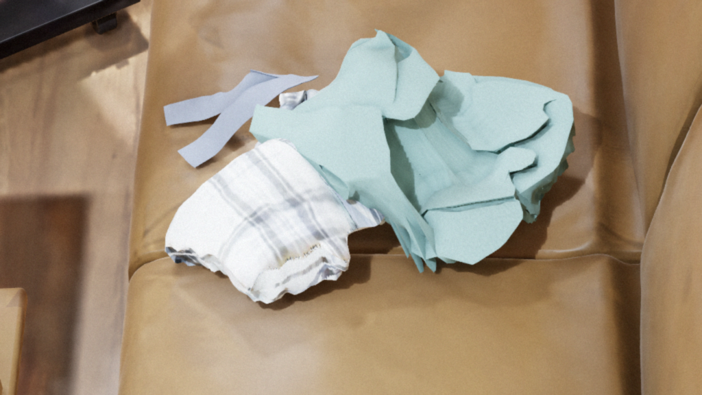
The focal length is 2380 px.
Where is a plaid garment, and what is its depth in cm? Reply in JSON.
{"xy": [274, 248], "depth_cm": 228.8}
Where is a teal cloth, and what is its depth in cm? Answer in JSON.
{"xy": [438, 158], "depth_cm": 239.9}
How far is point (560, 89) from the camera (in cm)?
255.0
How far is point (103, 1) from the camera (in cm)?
319.6
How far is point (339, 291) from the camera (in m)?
2.350
